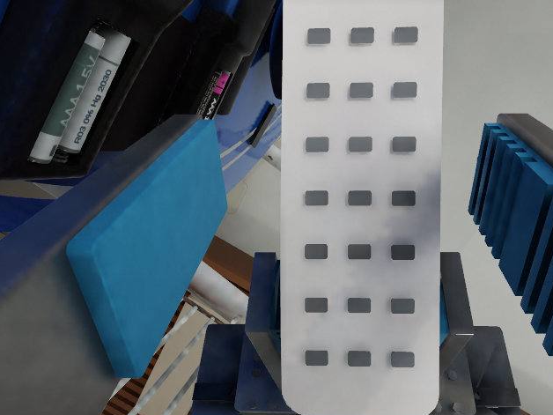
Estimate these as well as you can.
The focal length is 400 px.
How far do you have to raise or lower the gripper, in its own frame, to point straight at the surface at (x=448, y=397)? down 112 mm
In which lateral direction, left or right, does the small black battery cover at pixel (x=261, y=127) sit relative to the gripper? left
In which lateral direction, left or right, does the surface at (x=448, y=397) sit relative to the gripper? right
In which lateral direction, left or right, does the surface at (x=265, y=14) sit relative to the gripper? left
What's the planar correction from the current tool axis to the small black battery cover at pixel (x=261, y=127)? left 78 mm; down 87 mm
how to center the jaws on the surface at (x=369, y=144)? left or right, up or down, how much right 5 mm; up 2 mm
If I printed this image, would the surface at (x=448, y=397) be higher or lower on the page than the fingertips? lower
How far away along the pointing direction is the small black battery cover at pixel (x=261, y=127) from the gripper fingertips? 296 mm
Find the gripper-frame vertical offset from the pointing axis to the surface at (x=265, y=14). up 21 mm
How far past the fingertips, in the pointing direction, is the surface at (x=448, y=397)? 26 mm
